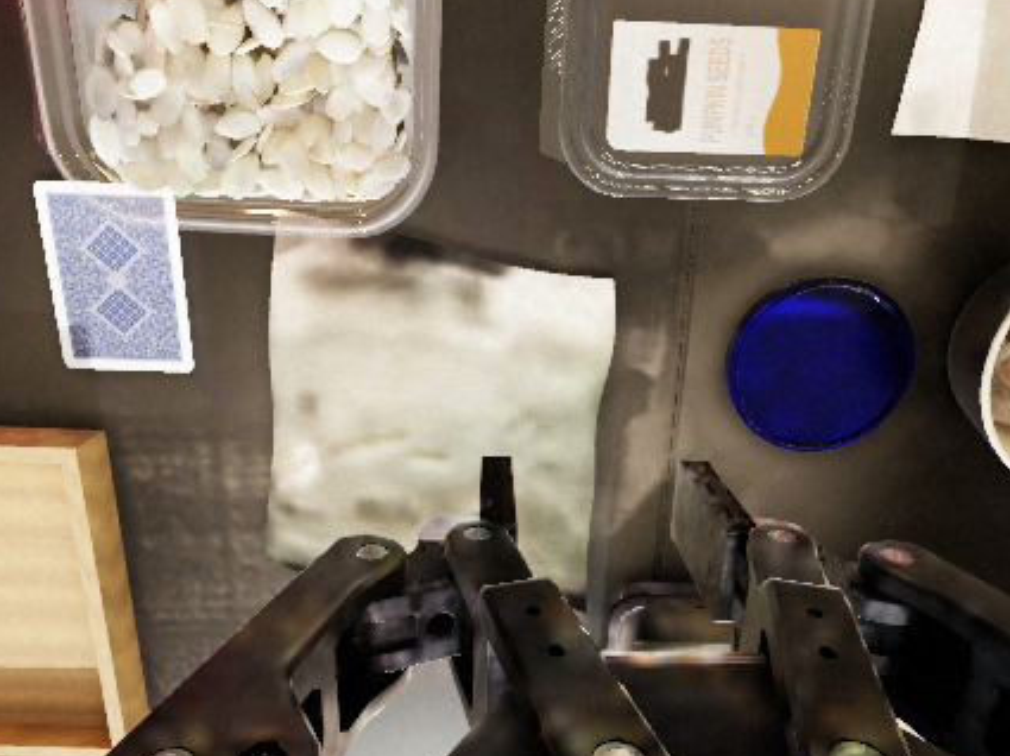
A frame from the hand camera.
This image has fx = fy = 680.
Grasp planning: width of the blue round lid near (816, 341)?
Answer:
3.4 inches.
